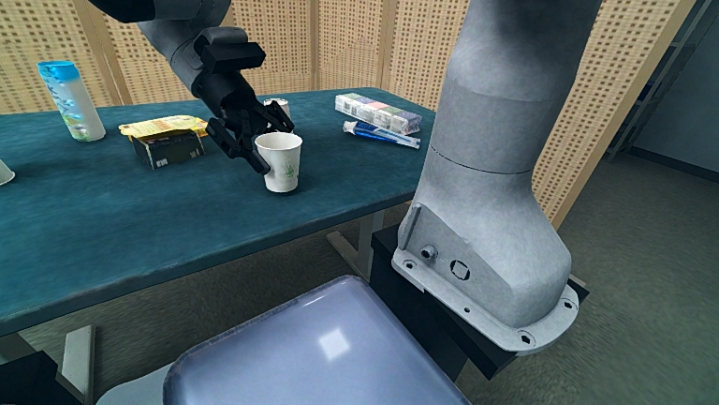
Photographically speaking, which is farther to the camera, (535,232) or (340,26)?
(340,26)

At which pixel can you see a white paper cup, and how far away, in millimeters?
(287, 164), 449 millimeters

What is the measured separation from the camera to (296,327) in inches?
10.33

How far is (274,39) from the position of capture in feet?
4.820

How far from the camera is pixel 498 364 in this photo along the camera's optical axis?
0.838 ft

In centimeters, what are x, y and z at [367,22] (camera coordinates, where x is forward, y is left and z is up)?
(136.5, -3.8, 86.1)

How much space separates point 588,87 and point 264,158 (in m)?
1.178

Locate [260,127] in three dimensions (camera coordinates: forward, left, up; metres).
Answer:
(0.464, 0.160, 0.122)

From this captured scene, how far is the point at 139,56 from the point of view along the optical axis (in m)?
1.128

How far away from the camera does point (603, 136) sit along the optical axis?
104.1 cm

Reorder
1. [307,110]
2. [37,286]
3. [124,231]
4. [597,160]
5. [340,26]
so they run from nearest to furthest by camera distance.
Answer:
1. [37,286]
2. [124,231]
3. [307,110]
4. [597,160]
5. [340,26]

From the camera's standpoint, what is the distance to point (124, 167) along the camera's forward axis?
52.7 cm

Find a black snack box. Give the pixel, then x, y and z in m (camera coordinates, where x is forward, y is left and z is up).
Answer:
(188, 144), at (0.559, 0.334, 0.113)

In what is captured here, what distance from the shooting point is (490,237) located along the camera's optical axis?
0.900 ft

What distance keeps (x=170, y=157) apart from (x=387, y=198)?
41.6 cm

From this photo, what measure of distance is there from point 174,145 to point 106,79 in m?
0.894

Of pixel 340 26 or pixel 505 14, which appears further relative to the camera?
pixel 340 26

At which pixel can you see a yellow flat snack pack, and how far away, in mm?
(179,125), 552 mm

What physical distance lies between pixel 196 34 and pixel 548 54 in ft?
1.488

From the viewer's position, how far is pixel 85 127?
1.916 feet
